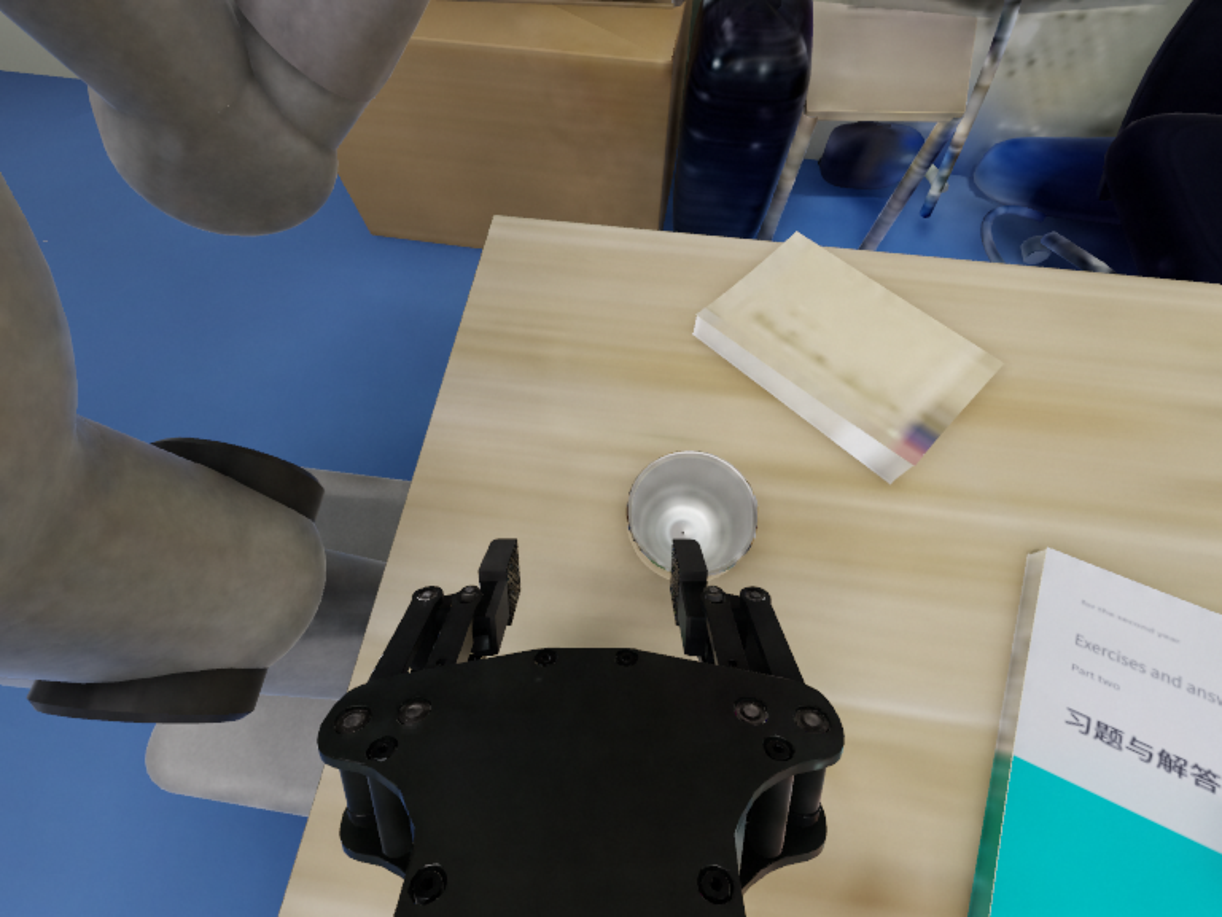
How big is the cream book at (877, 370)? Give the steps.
Physical size ≈ 18.8 cm
Edges: (749, 273), (948, 424)
Size in pixels = √((948 - 749)² + (424 - 273)²) = 250 px
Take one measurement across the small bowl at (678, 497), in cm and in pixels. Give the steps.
Physical size ≈ 7.8 cm
Edges: (626, 515), (758, 515)
Size in pixels = 758 - 626 = 132 px
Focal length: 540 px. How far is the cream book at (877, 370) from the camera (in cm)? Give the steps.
Distance from the camera = focal length · physical size / size in pixels = 540 · 18.8 / 250 = 40.6 cm
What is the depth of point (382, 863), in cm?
9.3
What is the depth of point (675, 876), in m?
0.070
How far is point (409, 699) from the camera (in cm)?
9.8
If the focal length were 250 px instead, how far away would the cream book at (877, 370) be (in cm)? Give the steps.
Distance from the camera = focal length · physical size / size in pixels = 250 · 18.8 / 250 = 18.8 cm
